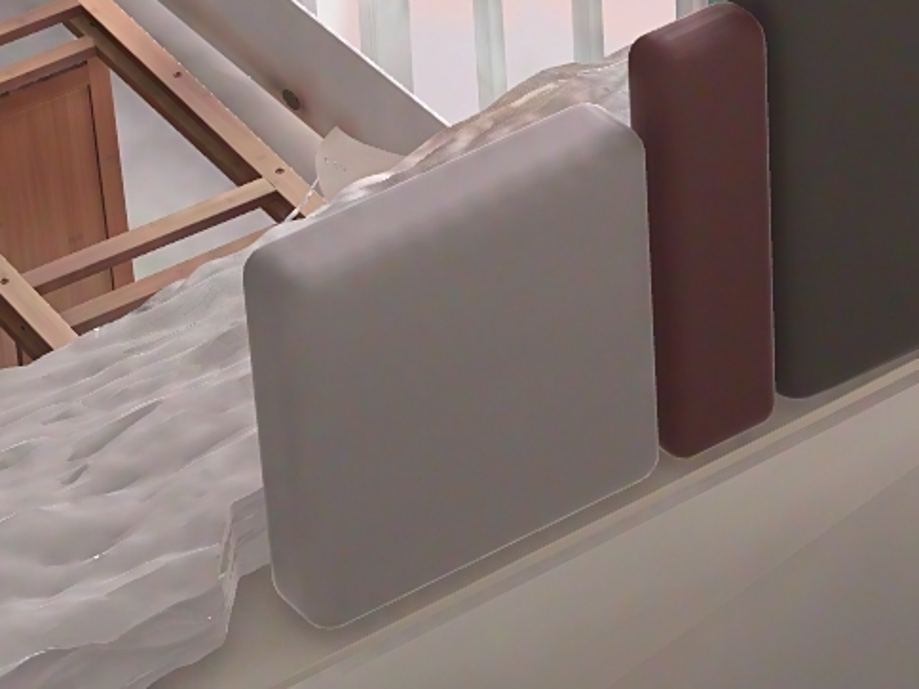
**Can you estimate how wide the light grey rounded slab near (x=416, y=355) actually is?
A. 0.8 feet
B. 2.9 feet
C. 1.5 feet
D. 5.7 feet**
A.

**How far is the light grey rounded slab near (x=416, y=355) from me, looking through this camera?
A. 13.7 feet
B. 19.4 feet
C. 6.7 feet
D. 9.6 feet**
D.

